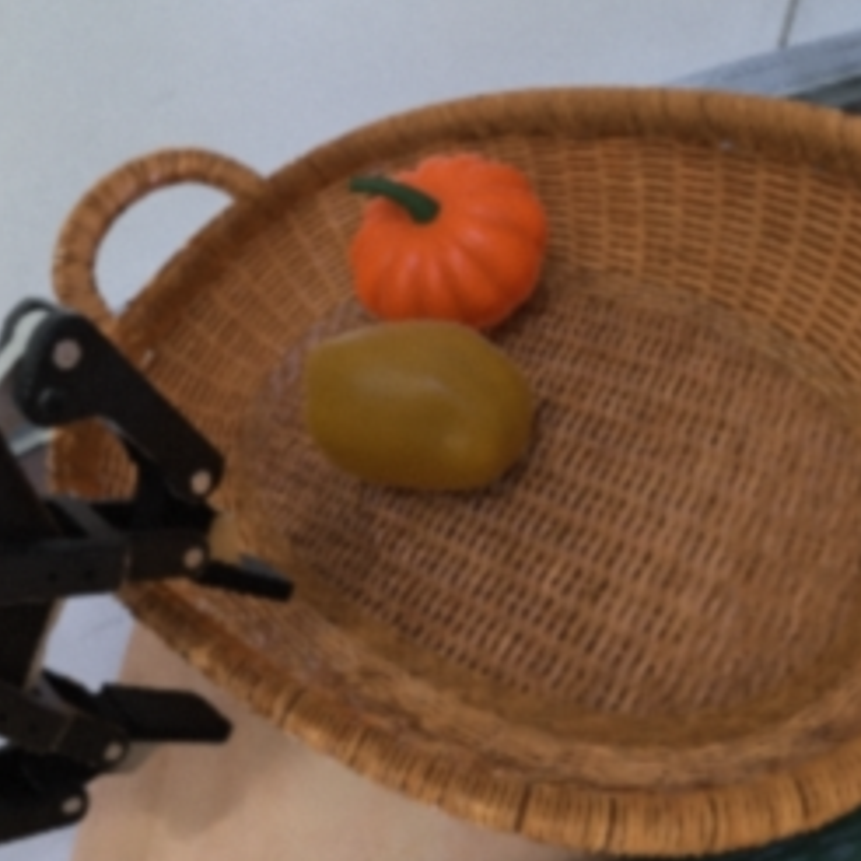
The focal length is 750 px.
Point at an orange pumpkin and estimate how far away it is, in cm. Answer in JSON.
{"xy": [467, 215], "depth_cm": 28.6}
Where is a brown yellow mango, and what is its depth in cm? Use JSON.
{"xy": [460, 386], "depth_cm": 24.6}
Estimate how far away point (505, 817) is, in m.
0.145
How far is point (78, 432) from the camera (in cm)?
26.8
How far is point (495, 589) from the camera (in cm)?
25.7
